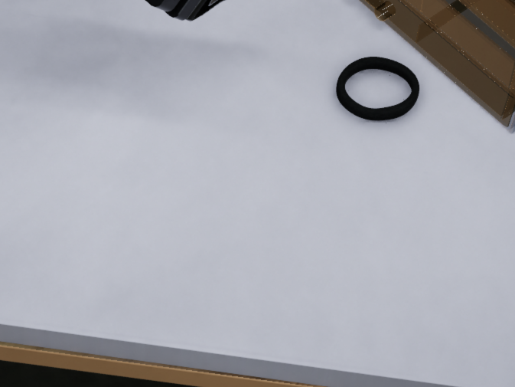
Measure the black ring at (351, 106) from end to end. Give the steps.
True size: about 4.9 cm
Endpoints: (336, 88), (419, 88)
Size in the image = 419 - 336 = 83 px
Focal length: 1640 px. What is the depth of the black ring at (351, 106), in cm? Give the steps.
Distance = focal length * true size / size in the image = 1640 * 4.9 / 83 = 96.8 cm
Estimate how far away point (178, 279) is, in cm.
91.4
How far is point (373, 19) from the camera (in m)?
1.027
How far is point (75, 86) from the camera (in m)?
0.995
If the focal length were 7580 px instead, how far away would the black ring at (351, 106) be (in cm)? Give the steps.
Distance = focal length * true size / size in the image = 7580 * 4.9 / 83 = 447.5 cm
